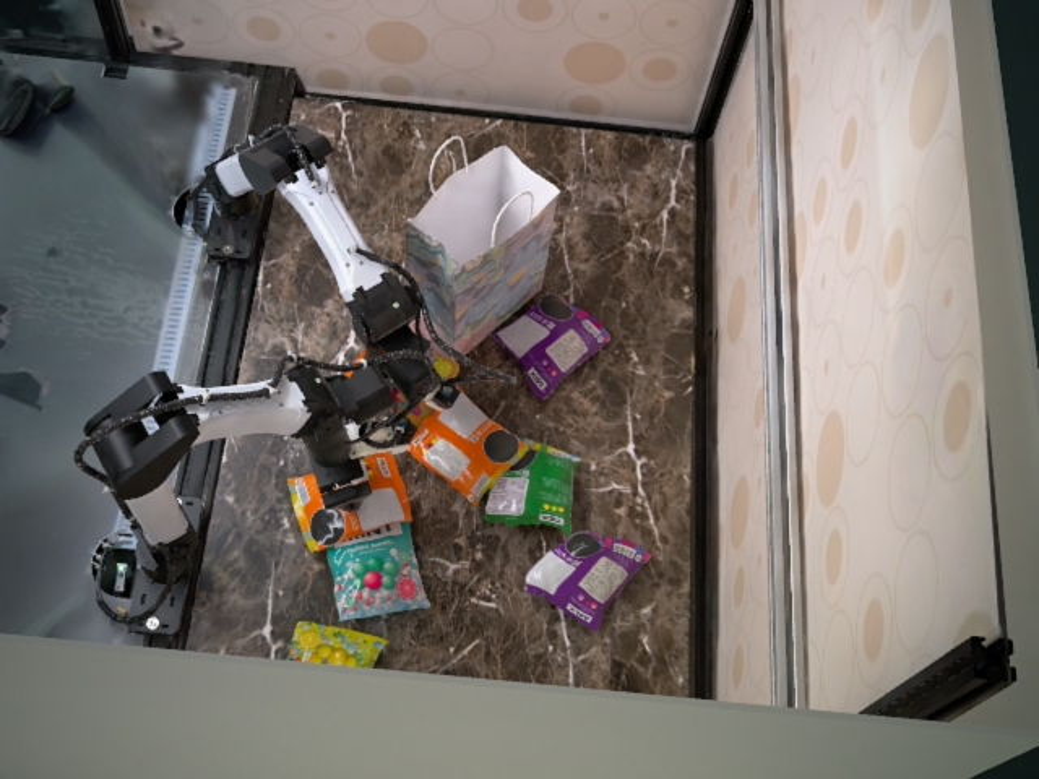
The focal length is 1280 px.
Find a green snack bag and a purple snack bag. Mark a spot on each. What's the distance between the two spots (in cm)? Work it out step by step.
Green snack bag: at (539, 489), depth ≈ 187.2 cm
Purple snack bag: at (578, 581), depth ≈ 182.2 cm
Gap in the image plane ≈ 13.9 cm
Depth gap = 187.2 - 182.2 = 5.0 cm
Total distance = √(gap in the image plane² + depth gap²) = √(13.9² + 5.0²) = 14.8 cm
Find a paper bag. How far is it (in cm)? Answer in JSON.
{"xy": [469, 253], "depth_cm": 204.9}
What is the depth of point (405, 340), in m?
1.744
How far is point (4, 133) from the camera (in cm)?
211.3
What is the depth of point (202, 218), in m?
2.092
